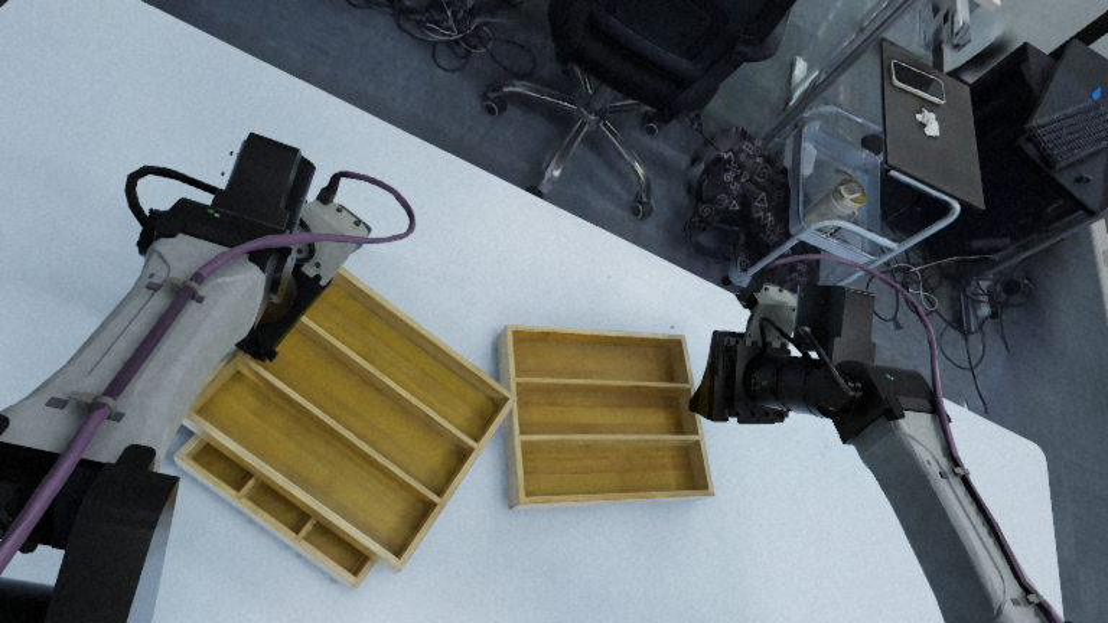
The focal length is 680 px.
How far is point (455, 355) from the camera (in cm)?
73.4
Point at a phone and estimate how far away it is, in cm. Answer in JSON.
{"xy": [898, 72], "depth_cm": 164.7}
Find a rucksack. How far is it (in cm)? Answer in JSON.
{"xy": [758, 202], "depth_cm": 195.1}
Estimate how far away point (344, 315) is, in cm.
74.2
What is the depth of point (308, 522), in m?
0.650
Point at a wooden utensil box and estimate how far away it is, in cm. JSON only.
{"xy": [634, 442], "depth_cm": 83.4}
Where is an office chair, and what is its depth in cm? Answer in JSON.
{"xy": [654, 52], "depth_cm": 150.1}
